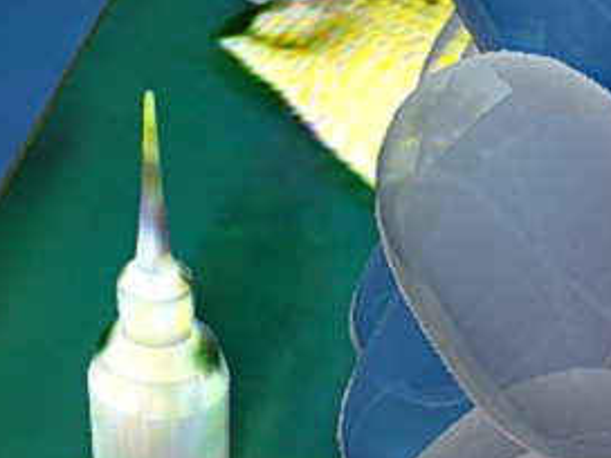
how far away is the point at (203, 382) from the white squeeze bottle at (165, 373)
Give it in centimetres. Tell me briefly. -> Straight line: 1.0 cm.
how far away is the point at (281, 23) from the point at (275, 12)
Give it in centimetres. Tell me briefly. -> Straight line: 1.1 cm.
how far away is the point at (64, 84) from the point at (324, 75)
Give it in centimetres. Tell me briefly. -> Straight line: 9.9 cm.
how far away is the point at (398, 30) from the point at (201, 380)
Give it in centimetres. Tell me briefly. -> Straight line: 24.0 cm.
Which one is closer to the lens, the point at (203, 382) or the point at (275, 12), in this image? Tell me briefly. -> The nearer one is the point at (203, 382).
